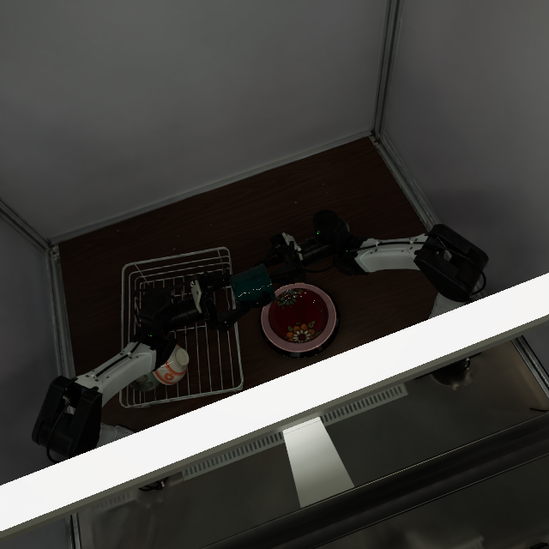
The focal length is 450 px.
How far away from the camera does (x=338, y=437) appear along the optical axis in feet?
3.608

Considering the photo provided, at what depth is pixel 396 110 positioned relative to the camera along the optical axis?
140.8 cm

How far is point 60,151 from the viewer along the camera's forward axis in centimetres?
122.3

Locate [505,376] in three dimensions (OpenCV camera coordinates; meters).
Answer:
(0.583, 0.257, 1.123)

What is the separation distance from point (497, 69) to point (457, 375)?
714mm

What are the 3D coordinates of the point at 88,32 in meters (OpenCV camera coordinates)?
(-0.412, -0.538, 0.989)

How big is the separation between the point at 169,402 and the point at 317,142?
0.970 metres

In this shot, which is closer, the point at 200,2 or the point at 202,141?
the point at 200,2

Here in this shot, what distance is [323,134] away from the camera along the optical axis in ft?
4.954

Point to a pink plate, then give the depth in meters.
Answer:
[320,339], 1.163 meters

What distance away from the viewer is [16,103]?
3.509ft

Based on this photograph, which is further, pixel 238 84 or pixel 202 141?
pixel 202 141

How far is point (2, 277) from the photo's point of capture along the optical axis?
1203mm

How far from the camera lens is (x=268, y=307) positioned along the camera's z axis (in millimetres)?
1219

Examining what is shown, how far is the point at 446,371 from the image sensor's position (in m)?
1.116

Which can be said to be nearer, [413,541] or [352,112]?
[413,541]

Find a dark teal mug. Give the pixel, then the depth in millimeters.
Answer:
(250,293), 981 millimeters

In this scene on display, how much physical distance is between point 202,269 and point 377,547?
33.54 inches

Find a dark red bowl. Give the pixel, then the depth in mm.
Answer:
(298, 319), 1194 mm

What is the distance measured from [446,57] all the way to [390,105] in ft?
1.238
